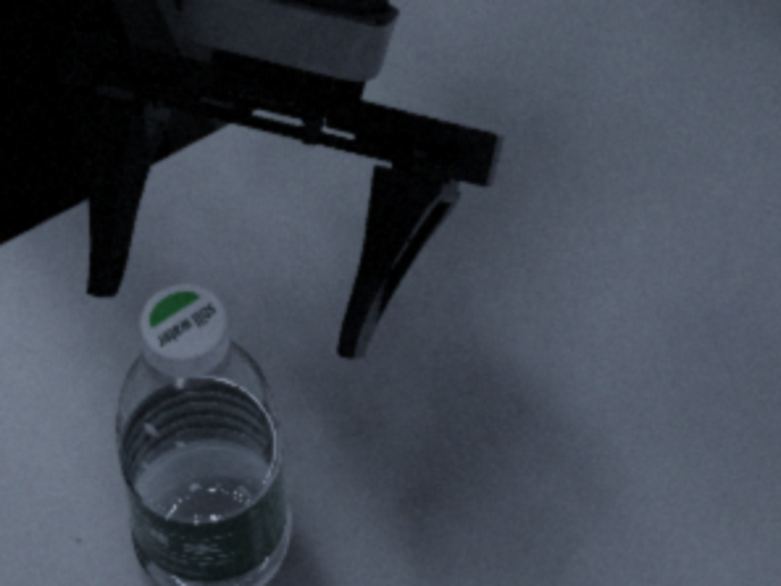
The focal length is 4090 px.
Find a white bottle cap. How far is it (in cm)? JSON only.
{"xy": [174, 337], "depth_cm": 141.5}
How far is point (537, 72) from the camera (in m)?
1.670
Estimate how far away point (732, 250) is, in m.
1.624
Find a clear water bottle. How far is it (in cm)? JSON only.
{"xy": [201, 463], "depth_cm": 145.7}
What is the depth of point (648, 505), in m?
1.572
